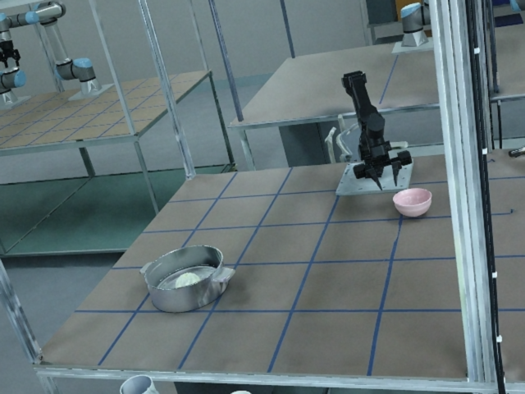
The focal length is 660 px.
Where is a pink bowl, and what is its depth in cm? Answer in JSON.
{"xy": [403, 203], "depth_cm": 212.6}
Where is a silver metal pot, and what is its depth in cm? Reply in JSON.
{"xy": [209, 267], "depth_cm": 204.4}
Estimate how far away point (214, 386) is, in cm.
227.5
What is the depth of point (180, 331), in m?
1.787
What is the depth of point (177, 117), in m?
2.664
